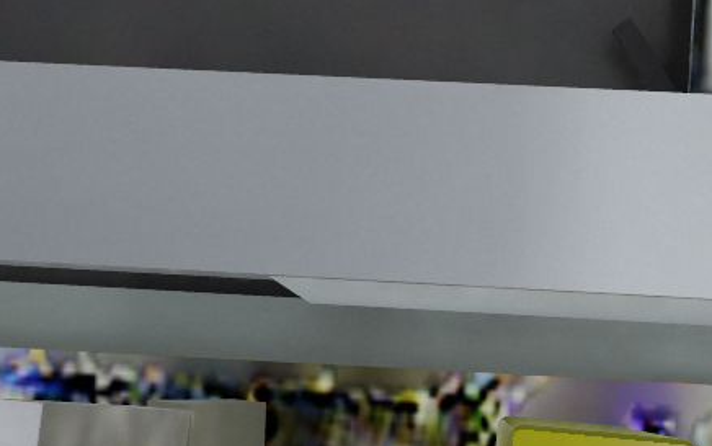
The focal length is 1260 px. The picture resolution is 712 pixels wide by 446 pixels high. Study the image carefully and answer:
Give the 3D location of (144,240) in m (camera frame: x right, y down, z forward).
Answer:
(-0.009, 0.001, 0.053)

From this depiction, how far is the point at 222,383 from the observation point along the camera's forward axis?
0.436ft

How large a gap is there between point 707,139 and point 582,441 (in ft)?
0.134

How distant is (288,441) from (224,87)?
0.083 m

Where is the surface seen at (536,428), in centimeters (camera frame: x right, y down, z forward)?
(1.3, 1.5, 8.8)

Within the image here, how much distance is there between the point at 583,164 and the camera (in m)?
0.051

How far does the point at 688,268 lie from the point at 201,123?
21 millimetres

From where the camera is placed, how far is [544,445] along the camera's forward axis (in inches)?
3.45

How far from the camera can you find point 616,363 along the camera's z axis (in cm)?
13.7

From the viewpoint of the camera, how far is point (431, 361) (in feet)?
0.456

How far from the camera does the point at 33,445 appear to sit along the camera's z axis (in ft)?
0.241

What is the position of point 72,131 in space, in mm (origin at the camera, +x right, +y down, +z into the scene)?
(-12, -4, 54)

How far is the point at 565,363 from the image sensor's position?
138 mm

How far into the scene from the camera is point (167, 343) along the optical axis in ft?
0.467

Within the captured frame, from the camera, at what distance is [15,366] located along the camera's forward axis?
135mm
